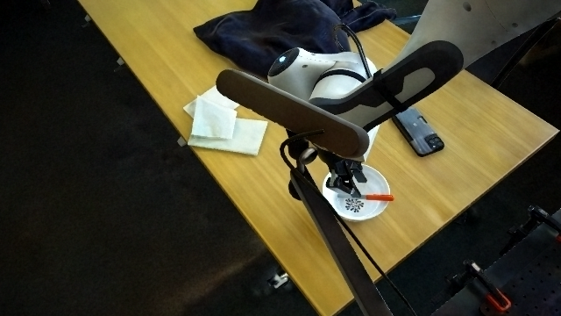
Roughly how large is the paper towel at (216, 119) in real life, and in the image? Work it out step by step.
Actual size ≈ 10.9 cm
Edges: (194, 116), (234, 123)
Apparent size = √((234 − 194)² + (123 − 116)²) = 41 px
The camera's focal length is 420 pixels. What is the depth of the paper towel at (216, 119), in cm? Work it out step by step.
Depth = focal length × actual size / apparent size = 420 × 10.9 / 41 = 111.7 cm
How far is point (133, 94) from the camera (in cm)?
233.2
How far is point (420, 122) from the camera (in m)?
1.09
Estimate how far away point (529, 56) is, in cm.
223.6
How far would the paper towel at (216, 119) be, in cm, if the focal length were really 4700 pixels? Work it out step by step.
Depth = focal length × actual size / apparent size = 4700 × 10.9 / 41 = 1249.5 cm
